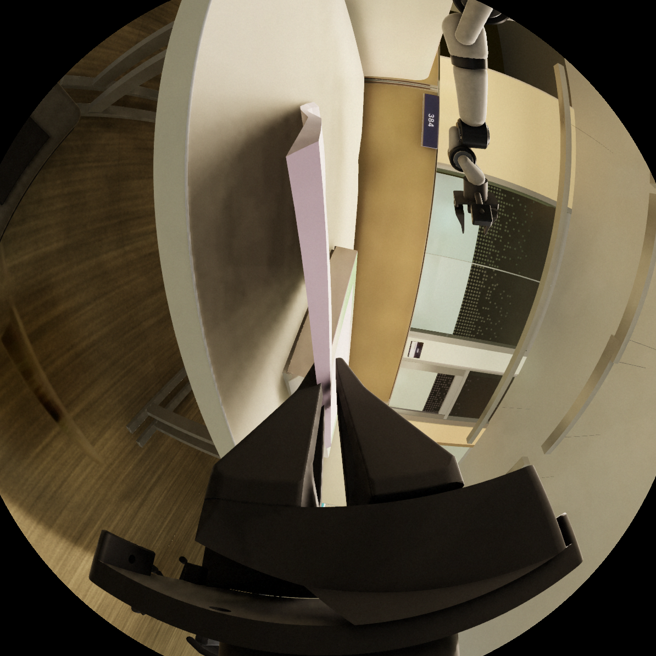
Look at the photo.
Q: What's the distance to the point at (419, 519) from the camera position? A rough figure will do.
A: 3 cm
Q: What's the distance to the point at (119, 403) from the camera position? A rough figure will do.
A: 77 cm
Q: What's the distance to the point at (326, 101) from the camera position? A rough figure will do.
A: 25 cm
